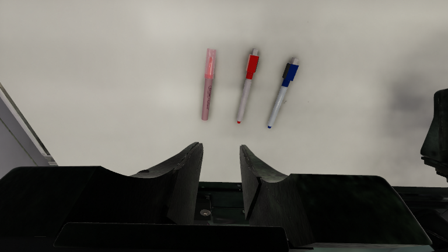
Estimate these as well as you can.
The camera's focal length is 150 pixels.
Question: What's the forward offset of the white pen at 249,82 from the fingertips along the tool axis, in centimetres?
Answer: About 11.4 cm along the axis.

Question: What lateral correction lines the TCP up with the red pen cap at 249,69, in centimetres?
Answer: Roughly 3.8 cm right for the red pen cap at 249,69.

Question: pointing line of jaws within 2.4 cm of the pink pen at 206,100
Answer: Nope.

Question: To grab point 374,84, do I steer left or right?
Answer: It's right for point 374,84.

